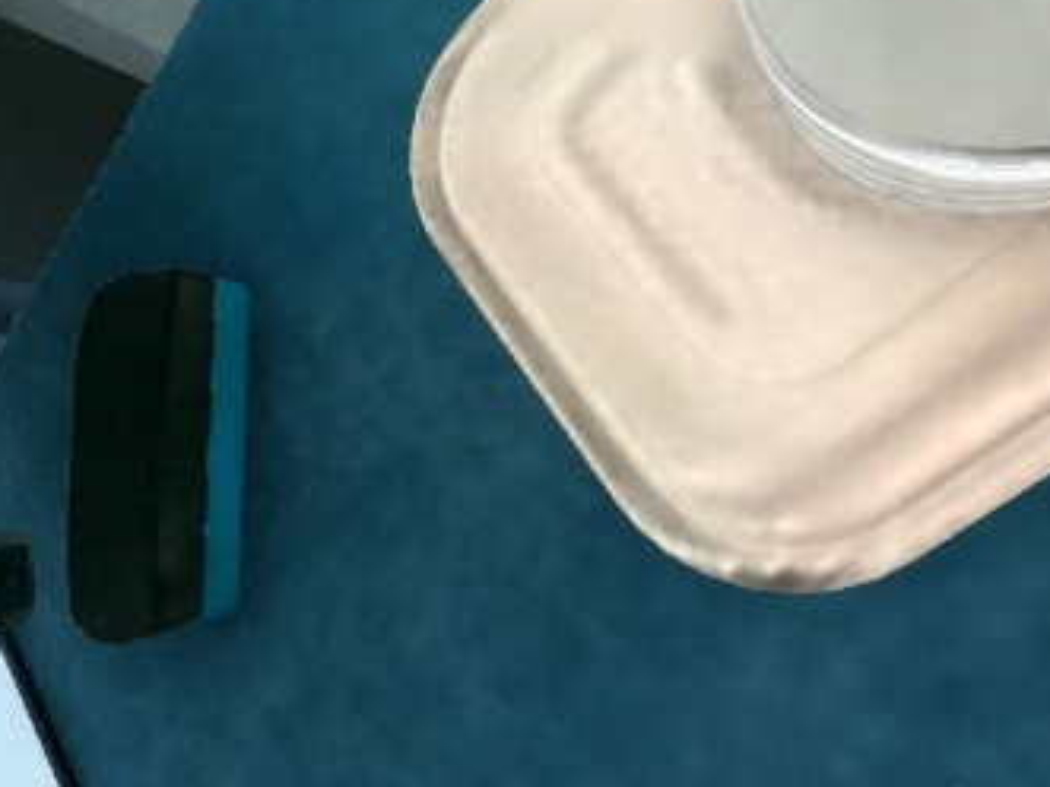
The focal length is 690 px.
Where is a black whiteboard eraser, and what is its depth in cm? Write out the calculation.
Pixel: (157, 360)
Edges: (150, 637), (163, 270)
Size in pixels = sqrt((163 - 150)**2 + (637 - 270)**2) = 367 px
Real size ~ 10.8 cm
Distance from the camera = focal length * real size / size in pixels = 690 * 10.8 / 367 = 20.3 cm
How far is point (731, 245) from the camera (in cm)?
11.3
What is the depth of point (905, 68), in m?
0.070
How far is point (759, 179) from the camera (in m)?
0.113
